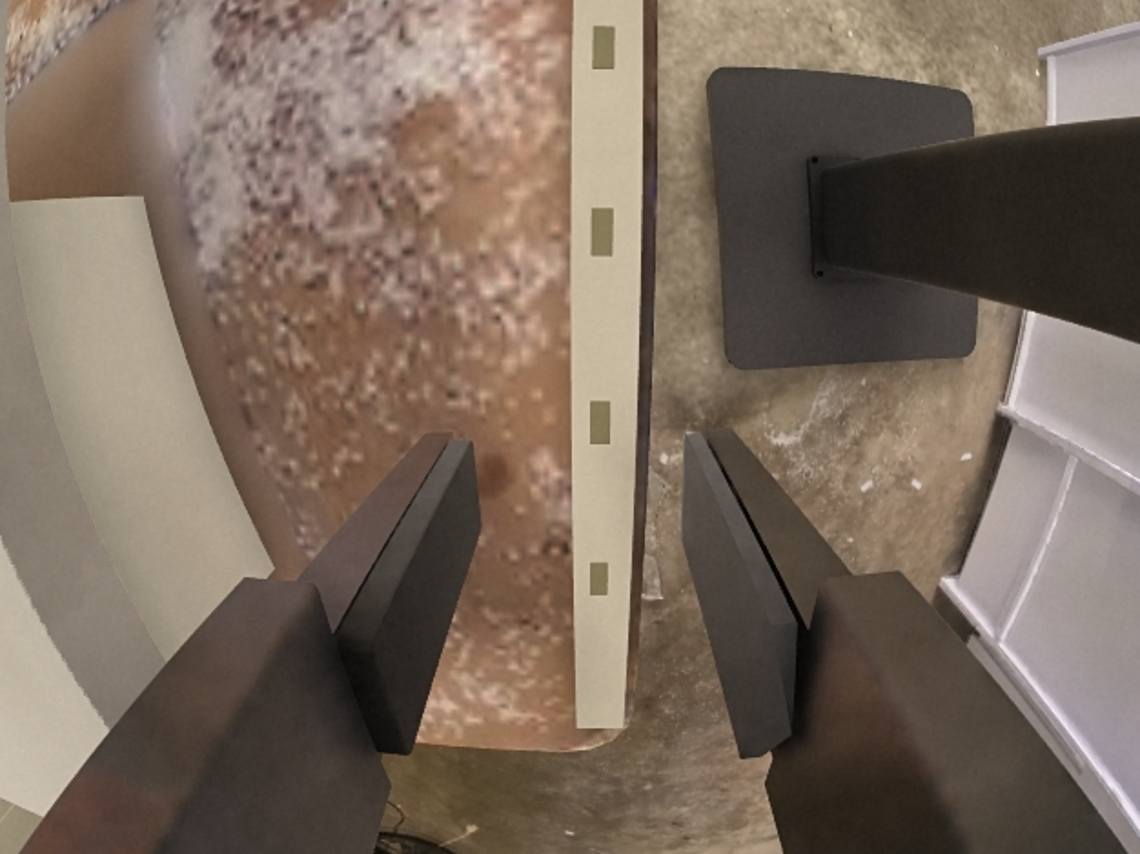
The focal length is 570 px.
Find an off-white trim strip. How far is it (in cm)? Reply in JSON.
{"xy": [605, 11], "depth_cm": 8.4}
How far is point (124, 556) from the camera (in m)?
0.082
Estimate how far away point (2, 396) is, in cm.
4.4
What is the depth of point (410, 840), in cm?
137.9
